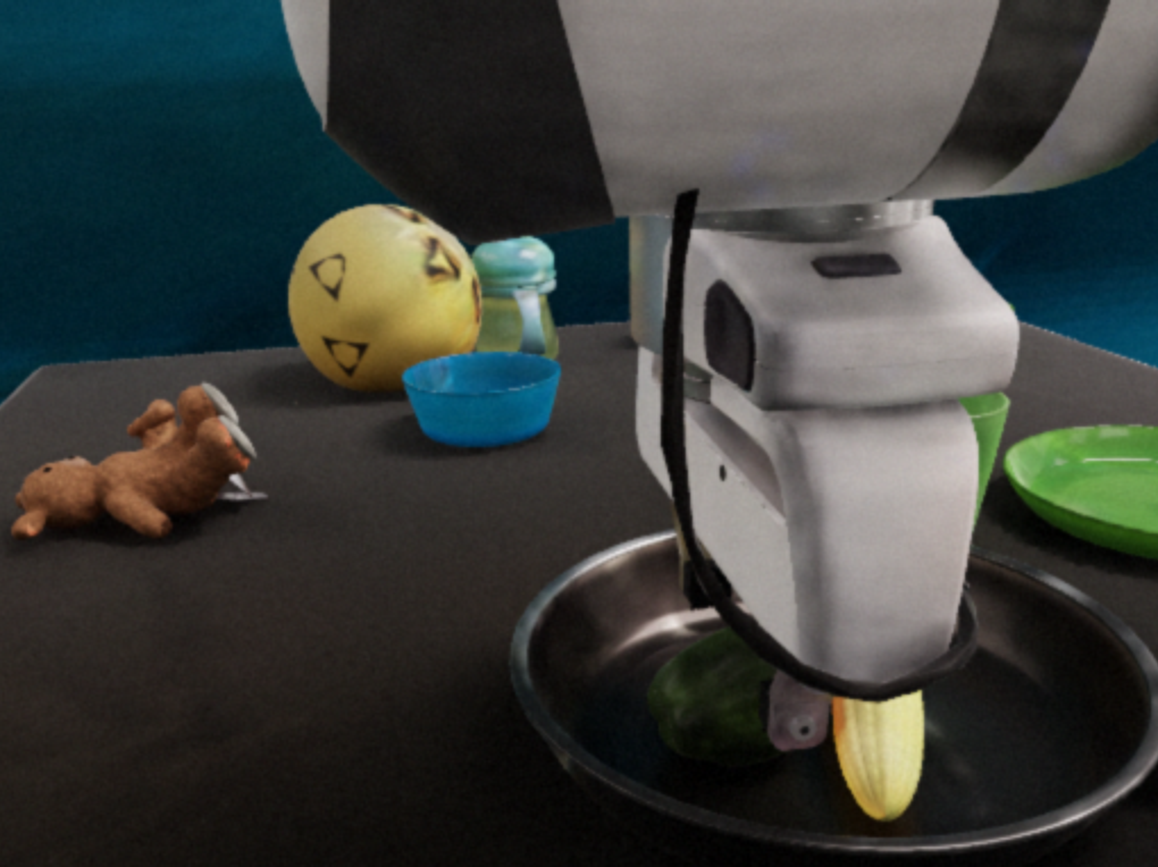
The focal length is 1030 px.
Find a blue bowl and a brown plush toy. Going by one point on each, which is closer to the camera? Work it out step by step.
Blue bowl: pixel (480, 389), depth ≈ 81.1 cm
Brown plush toy: pixel (162, 489), depth ≈ 61.2 cm
Depths: 61.2 < 81.1
Closer: brown plush toy
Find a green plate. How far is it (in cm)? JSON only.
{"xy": [1104, 480], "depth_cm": 63.6}
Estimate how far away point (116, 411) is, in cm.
85.2
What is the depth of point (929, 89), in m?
0.172
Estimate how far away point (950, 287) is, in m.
0.251
